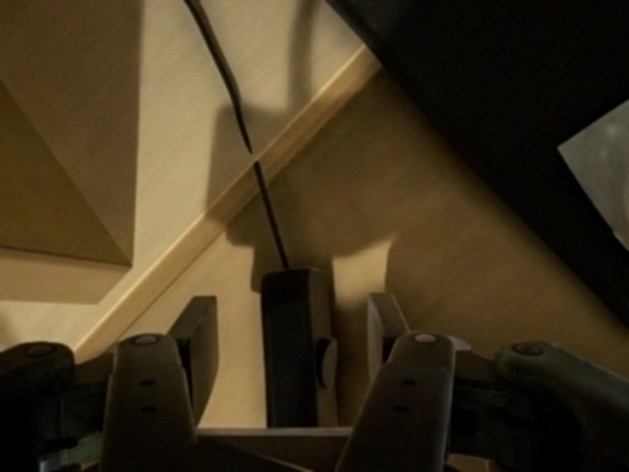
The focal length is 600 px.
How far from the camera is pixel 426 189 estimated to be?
0.18m

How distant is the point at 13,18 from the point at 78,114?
0.182 ft

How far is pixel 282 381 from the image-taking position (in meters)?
0.17

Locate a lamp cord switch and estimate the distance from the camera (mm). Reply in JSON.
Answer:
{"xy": [296, 376], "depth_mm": 168}

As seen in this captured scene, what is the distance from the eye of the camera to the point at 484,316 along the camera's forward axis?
0.17 meters

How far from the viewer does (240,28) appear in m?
0.19

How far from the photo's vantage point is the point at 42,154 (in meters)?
0.21

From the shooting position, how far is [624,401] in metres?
0.09

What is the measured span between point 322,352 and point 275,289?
2.2cm

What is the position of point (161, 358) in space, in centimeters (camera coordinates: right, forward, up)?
(-2.8, 11.0, -2.3)

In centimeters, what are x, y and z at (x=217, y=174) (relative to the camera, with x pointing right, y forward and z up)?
(-3.1, 18.9, 1.9)

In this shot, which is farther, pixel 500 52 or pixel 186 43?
pixel 186 43

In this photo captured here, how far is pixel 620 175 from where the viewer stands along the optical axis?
5.98 inches

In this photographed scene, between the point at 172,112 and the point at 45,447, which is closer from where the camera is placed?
the point at 45,447

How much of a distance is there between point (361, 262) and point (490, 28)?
0.255 feet

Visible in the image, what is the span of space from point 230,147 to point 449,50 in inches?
2.84

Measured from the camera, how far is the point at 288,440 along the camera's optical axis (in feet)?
0.29

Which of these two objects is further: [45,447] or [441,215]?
[441,215]
